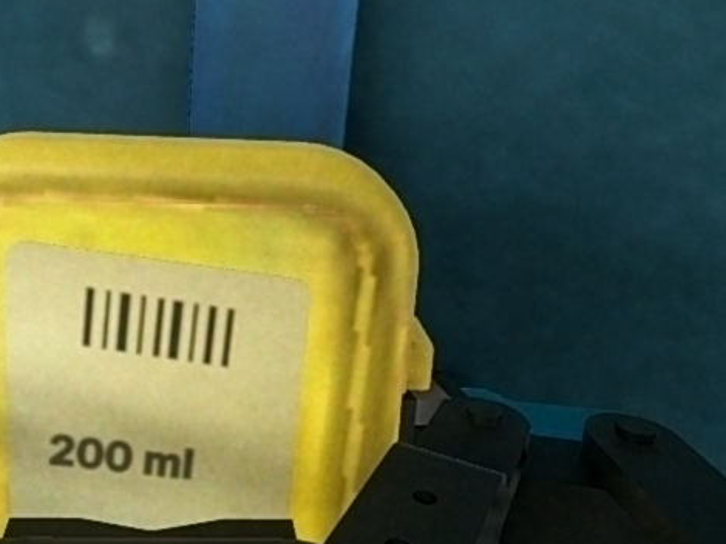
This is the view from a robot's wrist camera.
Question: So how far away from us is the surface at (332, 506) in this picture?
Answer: about 4.9 inches

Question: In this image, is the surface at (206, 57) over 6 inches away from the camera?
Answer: yep

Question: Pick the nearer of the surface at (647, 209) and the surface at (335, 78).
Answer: the surface at (335, 78)

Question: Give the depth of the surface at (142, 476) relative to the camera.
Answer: about 4.7 inches

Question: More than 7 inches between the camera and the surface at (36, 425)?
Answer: nope

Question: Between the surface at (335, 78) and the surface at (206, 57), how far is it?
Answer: about 1.7 inches

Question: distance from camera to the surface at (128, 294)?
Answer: about 4.3 inches

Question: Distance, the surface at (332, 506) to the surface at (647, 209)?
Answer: about 9.0 inches

